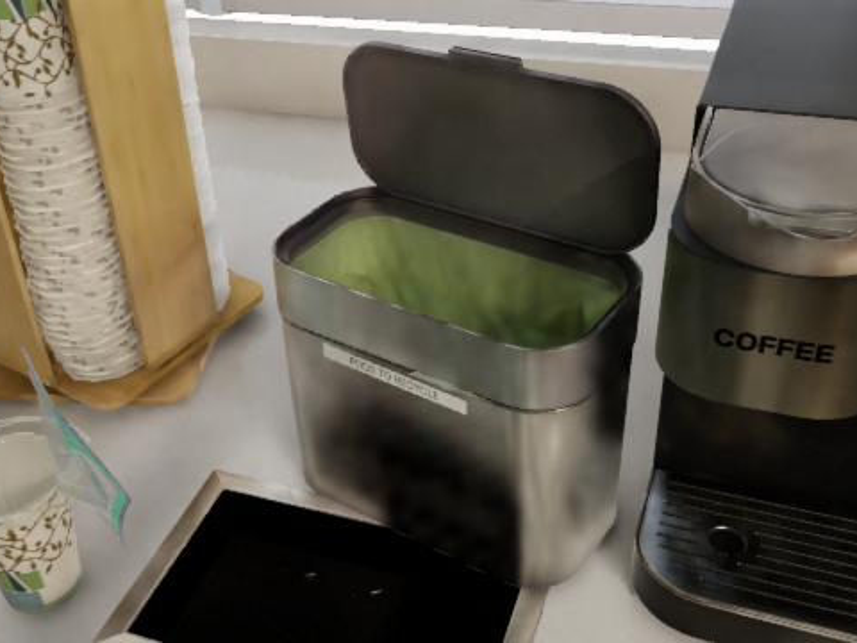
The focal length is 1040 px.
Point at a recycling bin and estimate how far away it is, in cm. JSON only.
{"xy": [440, 365], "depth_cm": 66.6}
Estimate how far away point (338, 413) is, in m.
0.762
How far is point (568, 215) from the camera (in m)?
0.701
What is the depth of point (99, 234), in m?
0.871
